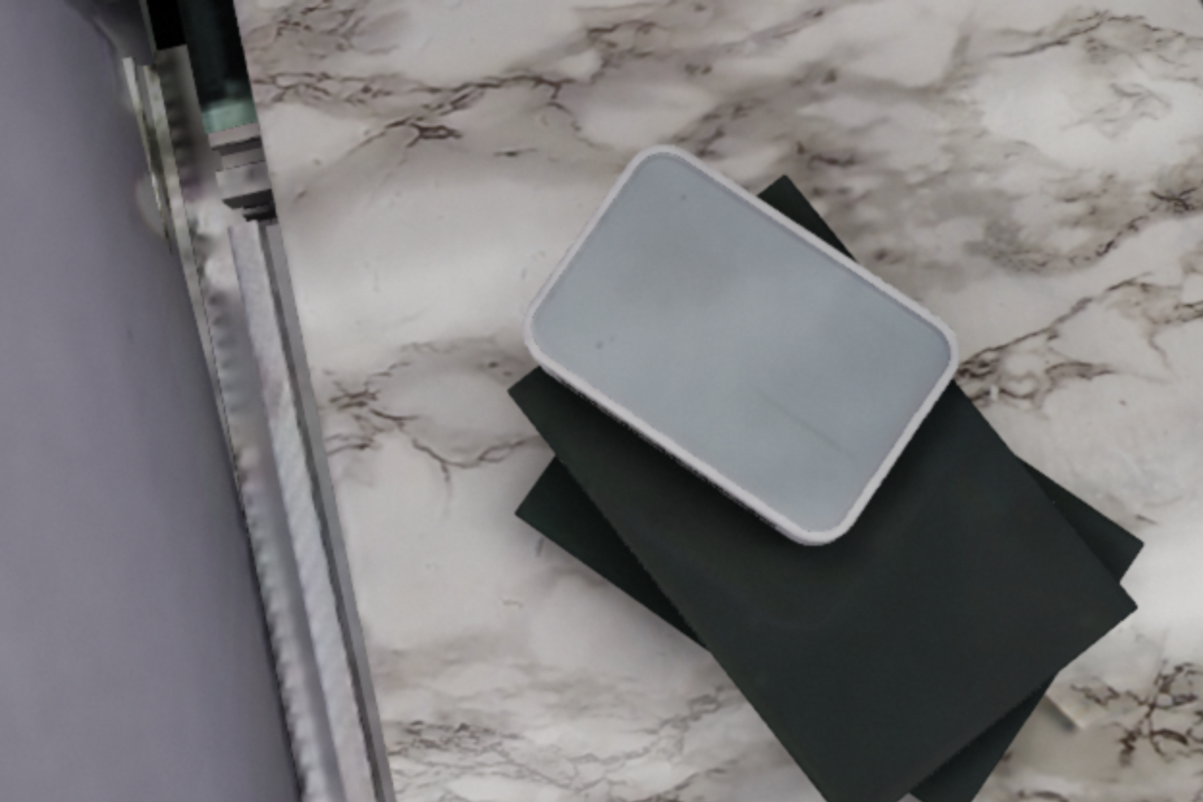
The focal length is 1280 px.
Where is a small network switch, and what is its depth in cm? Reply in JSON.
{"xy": [702, 332], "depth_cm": 34.0}
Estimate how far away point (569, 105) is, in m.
0.42
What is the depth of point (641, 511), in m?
0.36
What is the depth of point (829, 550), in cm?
35.7
